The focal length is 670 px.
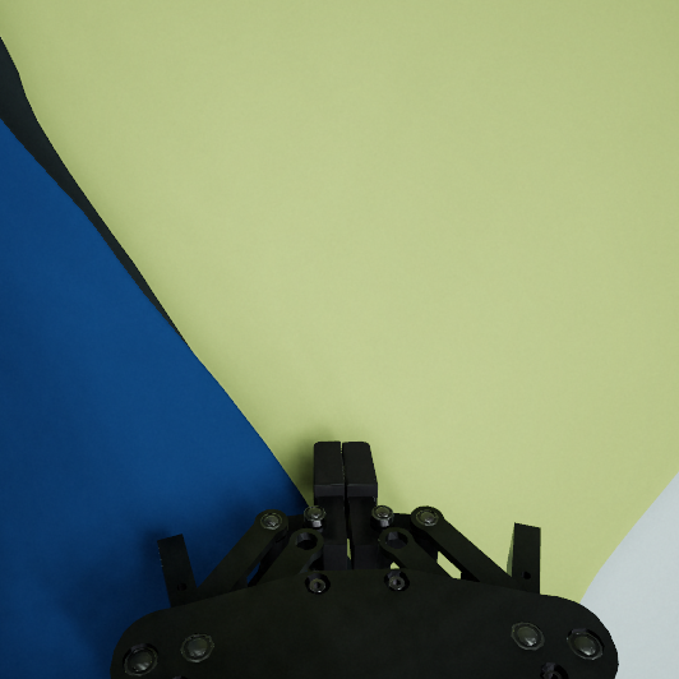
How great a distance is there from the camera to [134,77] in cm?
16.5

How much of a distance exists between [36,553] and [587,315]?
0.18 meters

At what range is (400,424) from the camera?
0.652ft

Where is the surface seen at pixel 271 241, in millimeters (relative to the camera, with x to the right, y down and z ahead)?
(-18, -26, 181)

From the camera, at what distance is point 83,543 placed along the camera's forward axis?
0.15m

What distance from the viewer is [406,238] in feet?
0.66

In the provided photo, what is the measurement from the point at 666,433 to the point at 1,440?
219 millimetres

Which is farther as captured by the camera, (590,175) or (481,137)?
(590,175)

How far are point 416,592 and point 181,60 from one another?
0.14 m

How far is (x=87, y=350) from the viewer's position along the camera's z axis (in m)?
0.15

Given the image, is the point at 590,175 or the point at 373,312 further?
the point at 590,175

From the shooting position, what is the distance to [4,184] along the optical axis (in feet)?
0.47

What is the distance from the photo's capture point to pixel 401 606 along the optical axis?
0.13 meters

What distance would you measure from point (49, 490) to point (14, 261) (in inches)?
2.02

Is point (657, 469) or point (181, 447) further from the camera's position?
point (657, 469)

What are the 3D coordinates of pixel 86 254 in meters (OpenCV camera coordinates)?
(-0.058, -0.019, 0.151)

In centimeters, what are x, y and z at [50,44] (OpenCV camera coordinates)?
(-6.8, -6.9, 15.6)

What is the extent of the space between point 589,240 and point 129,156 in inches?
6.01

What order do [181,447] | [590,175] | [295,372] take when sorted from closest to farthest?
[181,447], [295,372], [590,175]

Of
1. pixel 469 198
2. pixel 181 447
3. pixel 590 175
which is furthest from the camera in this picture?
pixel 590 175

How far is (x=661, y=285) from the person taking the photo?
247mm

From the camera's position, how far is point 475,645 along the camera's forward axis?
0.400 feet

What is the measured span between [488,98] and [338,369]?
99 mm
